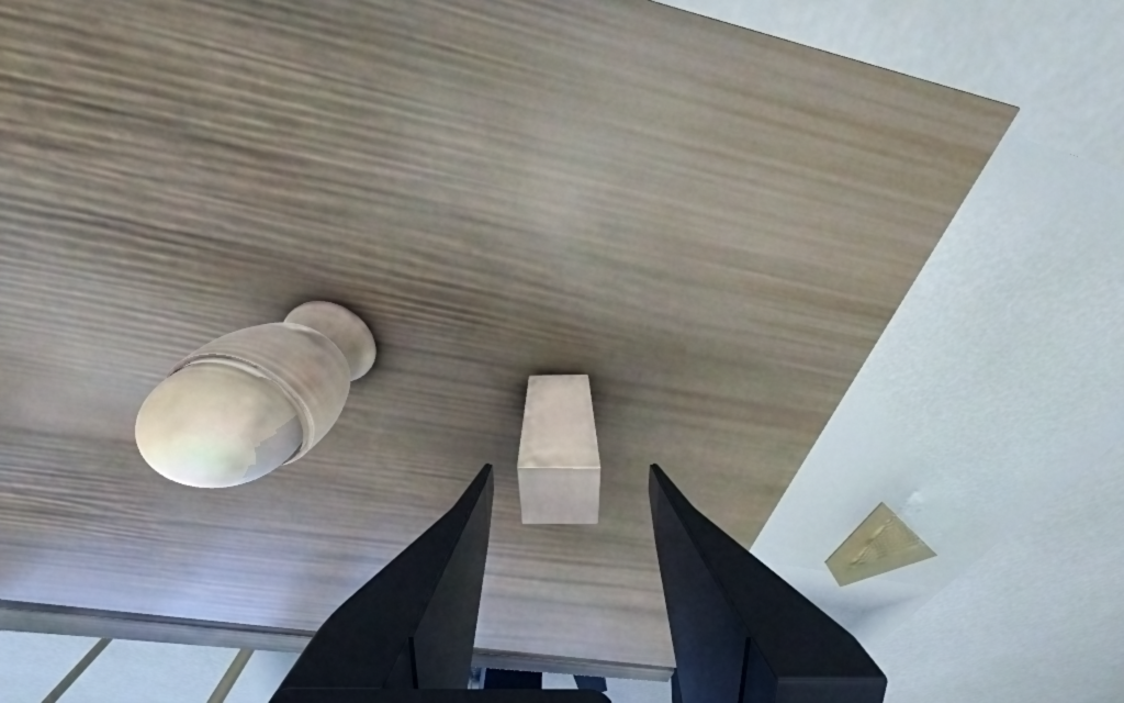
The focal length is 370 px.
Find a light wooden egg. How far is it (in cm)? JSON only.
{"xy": [202, 435], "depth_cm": 10.2}
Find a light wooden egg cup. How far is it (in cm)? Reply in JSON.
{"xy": [321, 391], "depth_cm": 13.0}
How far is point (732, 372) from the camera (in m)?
0.186
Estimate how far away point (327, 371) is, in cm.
13.5
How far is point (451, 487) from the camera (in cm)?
22.0
